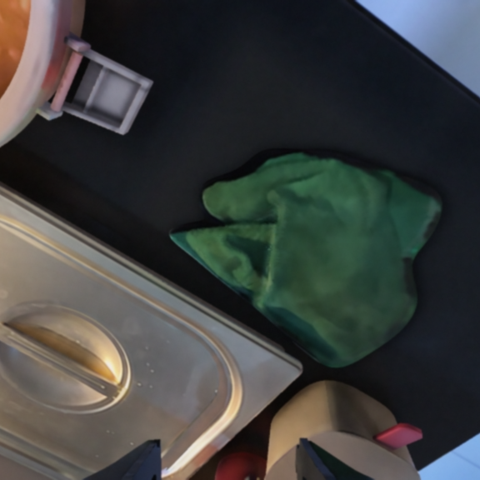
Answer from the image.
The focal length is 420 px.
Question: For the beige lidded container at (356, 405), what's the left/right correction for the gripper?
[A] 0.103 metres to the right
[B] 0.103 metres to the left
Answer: [A]

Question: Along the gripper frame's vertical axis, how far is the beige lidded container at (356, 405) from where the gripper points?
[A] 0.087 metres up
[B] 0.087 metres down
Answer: [B]

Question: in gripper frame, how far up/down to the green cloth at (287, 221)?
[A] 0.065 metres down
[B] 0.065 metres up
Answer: [B]

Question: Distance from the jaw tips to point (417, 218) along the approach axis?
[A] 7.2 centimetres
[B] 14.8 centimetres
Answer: [B]

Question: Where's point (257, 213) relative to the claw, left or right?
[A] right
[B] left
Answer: [A]

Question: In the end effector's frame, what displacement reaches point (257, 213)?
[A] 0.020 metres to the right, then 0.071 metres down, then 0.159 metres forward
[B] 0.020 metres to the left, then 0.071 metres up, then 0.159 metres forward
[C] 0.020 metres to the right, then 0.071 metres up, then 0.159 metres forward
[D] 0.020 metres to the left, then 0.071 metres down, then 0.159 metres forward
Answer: [C]

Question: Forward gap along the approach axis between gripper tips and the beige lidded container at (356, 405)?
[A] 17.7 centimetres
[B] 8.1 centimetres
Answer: [A]

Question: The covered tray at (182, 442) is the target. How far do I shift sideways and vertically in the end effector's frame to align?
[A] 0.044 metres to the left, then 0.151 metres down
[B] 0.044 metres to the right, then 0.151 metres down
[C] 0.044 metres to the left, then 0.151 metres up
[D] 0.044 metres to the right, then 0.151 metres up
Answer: [A]

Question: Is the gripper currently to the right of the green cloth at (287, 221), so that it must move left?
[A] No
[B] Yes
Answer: [A]

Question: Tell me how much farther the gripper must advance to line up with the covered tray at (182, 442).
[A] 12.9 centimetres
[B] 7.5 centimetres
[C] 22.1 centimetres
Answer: [C]

